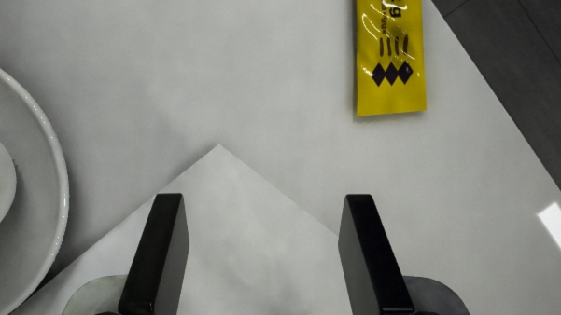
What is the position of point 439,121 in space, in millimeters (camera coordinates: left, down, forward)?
(-72, -16, 181)

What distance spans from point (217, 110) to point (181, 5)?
4.9 cm

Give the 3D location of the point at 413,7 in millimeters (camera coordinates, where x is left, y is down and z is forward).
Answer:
(-57, -65, 171)

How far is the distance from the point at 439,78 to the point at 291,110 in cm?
6.9

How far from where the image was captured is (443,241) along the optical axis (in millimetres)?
184

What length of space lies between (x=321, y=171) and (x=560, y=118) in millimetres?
1175

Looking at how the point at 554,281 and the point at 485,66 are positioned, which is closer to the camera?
the point at 554,281

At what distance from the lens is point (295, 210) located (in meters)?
0.176

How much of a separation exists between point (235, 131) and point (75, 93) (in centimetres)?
7.3

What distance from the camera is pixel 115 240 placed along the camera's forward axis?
0.552 ft

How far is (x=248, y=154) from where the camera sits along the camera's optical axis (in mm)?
175

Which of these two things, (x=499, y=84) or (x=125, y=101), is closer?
(x=125, y=101)

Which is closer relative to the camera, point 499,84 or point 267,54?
point 267,54

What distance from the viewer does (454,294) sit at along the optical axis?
8.4 centimetres

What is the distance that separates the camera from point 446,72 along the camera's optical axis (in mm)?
180

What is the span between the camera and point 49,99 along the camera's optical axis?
166 millimetres

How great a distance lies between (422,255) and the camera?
0.184 metres
